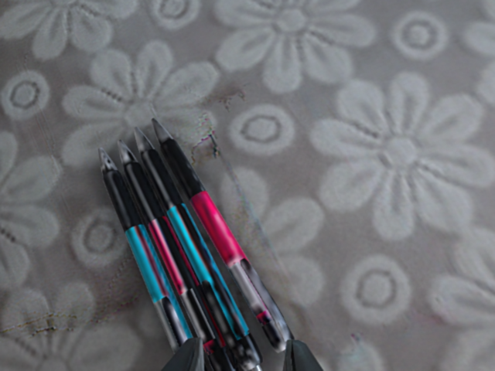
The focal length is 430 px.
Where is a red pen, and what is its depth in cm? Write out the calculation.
Pixel: (214, 348)
Edge pixels: (181, 302), (204, 291)
Size in the image = √((204 − 181)² + (302 − 291)²) = 25 px
True size ≈ 1.2 cm
Distance = focal length × true size ÷ size in the image = 430 × 1.2 ÷ 25 = 20.6 cm
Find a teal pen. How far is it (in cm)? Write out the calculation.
Pixel: (165, 293)
Edge pixels: (148, 292), (169, 283)
Size in the image = √((169 − 148)² + (292 − 283)²) = 23 px
True size ≈ 1.1 cm
Distance = focal length × true size ÷ size in the image = 430 × 1.1 ÷ 23 = 20.6 cm
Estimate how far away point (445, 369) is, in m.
0.191
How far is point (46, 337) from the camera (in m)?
0.208
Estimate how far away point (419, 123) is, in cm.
22.2
